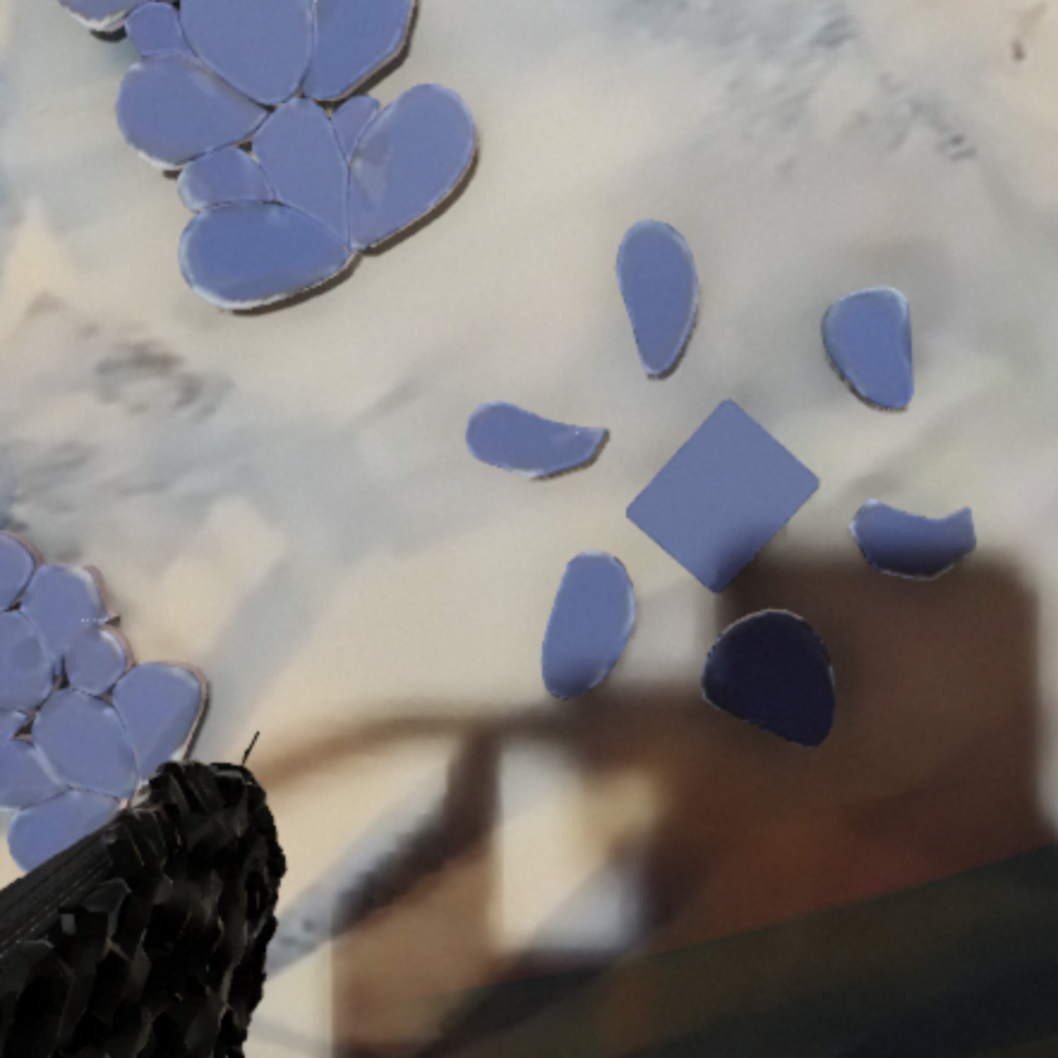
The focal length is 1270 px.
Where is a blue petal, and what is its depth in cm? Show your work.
Location: (358, 15)
Edge pixels: (316, 19), (405, 38)
Span in pixels = √((405 - 316)² + (38 - 19)²) = 91 px
Actual span ≈ 1.2 cm
Depth = focal length · actual span / span in pixels = 1270 · 1.2 / 91 = 16.7 cm
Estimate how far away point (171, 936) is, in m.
0.083
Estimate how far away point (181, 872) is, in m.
0.084
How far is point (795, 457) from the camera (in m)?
0.176
